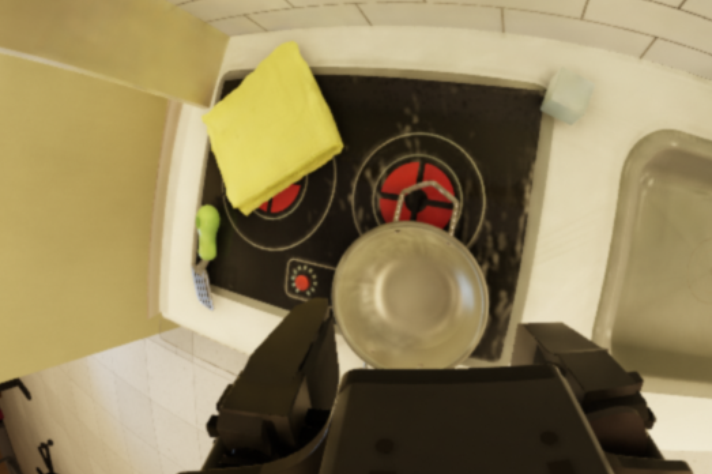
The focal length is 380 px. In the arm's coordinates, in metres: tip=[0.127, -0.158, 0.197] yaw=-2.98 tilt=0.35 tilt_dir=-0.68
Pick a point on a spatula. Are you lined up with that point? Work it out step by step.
Spatula: at (204, 296)
Going straight down, the gripper lands at: (467, 278)
Error right in the picture ≈ -0.217 m
Error up in the picture ≈ -0.026 m
Picture right, in the arm's axes = (cos(yaw), sin(yaw)) = (cos(-2.98), sin(-2.98)) = (-0.987, -0.161)
Picture up, in the arm's axes = (-sin(yaw), cos(yaw)) = (0.161, -0.987)
Move = error right × picture right + error up × picture up = -0.217 × (-0.987, -0.161) + (-0.026) × (0.161, -0.987) = (0.210, 0.061) m
Target = tip + move = (0.127, -0.158) + (0.210, 0.061) = (0.337, -0.097) m
Distance to move = √(0.210² + 0.061²) = 0.219 m
Lined up (within 0.02 m)? 0.219 ≥ 0.02, so no
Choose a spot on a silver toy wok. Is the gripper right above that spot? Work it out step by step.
Silver toy wok: at (439, 288)
Going straight down, the gripper lands at: (467, 278)
Error right in the picture ≈ -0.020 m
Error up in the picture ≈ -0.008 m
Picture right, in the arm's axes = (cos(yaw), sin(yaw)) = (cos(-2.98), sin(-2.98)) = (-0.987, -0.161)
Picture up, in the arm's axes = (-sin(yaw), cos(yaw)) = (0.161, -0.987)
Move = error right × picture right + error up × picture up = -0.020 × (-0.987, -0.161) + (-0.008) × (0.161, -0.987) = (0.018, 0.011) m
Target = tip + move = (0.127, -0.158) + (0.018, 0.011) = (0.145, -0.147) m
Distance to move = √(0.018² + 0.011²) = 0.021 m
Lined up (within 0.02 m)? 0.021 ≥ 0.02, so no
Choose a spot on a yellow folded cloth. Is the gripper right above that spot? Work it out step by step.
Yellow folded cloth: at (292, 113)
Going straight down, the gripper lands at: (467, 278)
Error right in the picture ≈ -0.128 m
Error up in the picture ≈ 0.116 m
Picture right, in the arm's axes = (cos(yaw), sin(yaw)) = (cos(-2.98), sin(-2.98)) = (-0.987, -0.161)
Picture up, in the arm's axes = (-sin(yaw), cos(yaw)) = (0.161, -0.987)
Move = error right × picture right + error up × picture up = -0.128 × (-0.987, -0.161) + 0.116 × (0.161, -0.987) = (0.145, -0.094) m
Target = tip + move = (0.127, -0.158) + (0.145, -0.094) = (0.272, -0.252) m
Distance to move = √(0.145² + (-0.094)²) = 0.173 m
Lined up (within 0.02 m)? 0.173 ≥ 0.02, so no
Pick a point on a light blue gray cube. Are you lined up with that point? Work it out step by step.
Light blue gray cube: at (572, 106)
Going straight down, the gripper lands at: (467, 278)
Error right in the picture ≈ 0.065 m
Error up in the picture ≈ 0.105 m
Picture right, in the arm's axes = (cos(yaw), sin(yaw)) = (cos(-2.98), sin(-2.98)) = (-0.987, -0.161)
Picture up, in the arm's axes = (-sin(yaw), cos(yaw)) = (0.161, -0.987)
Move = error right × picture right + error up × picture up = 0.065 × (-0.987, -0.161) + 0.105 × (0.161, -0.987) = (-0.047, -0.114) m
Target = tip + move = (0.127, -0.158) + (-0.047, -0.114) = (0.080, -0.272) m
Distance to move = √((-0.047)² + (-0.114)²) = 0.123 m
Lined up (within 0.02 m)? 0.123 ≥ 0.02, so no
